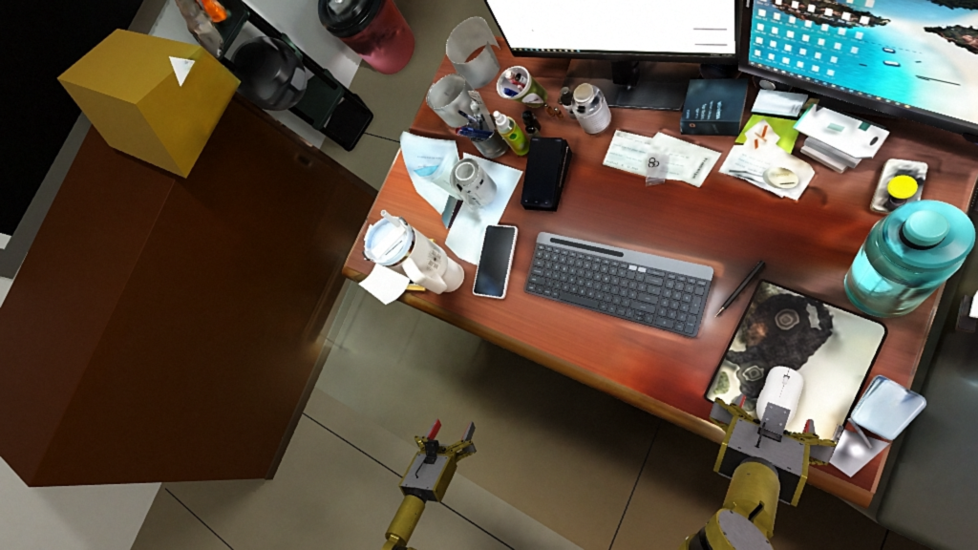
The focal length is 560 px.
Check the length of the dark grey keyboard. Reply in plain English. My estimate is 0.36m.
Can you estimate how wide the dark grey keyboard actually is? Reply in plain English. That'd be about 0.14m.
